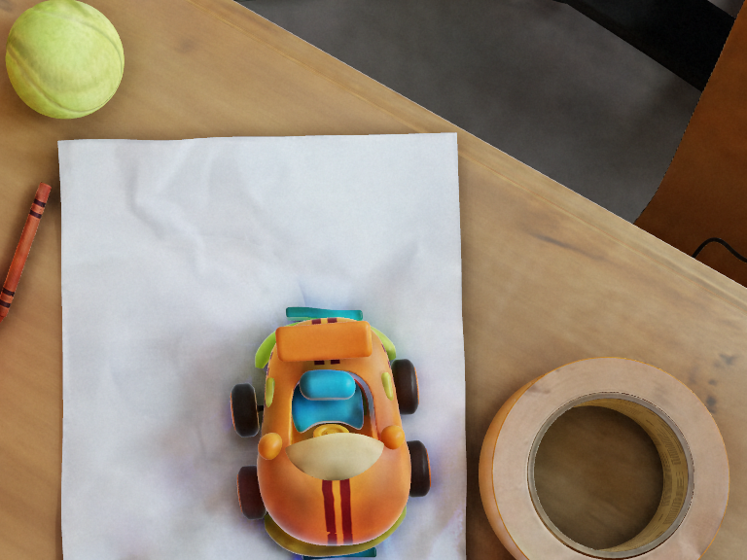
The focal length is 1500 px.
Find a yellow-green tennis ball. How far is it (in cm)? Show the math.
Pixel: (85, 70)
Opposite edges: (5, 59), (124, 59)
Apparent span = 124 - 5 = 119 px
Physical span ≈ 6.2 cm
Distance = focal length × physical span / apparent span = 1500 × 6.2 / 119 = 78.2 cm
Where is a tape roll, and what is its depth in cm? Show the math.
Pixel: (686, 462)
Opposite edges: (479, 458), (727, 458)
Apparent span = 727 - 479 = 248 px
Physical span ≈ 12.1 cm
Distance = focal length × physical span / apparent span = 1500 × 12.1 / 248 = 73.2 cm
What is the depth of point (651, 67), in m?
1.569
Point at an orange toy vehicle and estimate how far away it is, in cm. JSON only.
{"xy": [322, 399], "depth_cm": 75.2}
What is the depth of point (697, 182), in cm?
105.3
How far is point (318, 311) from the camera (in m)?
0.785
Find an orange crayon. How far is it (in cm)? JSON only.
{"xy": [16, 263], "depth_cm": 80.6}
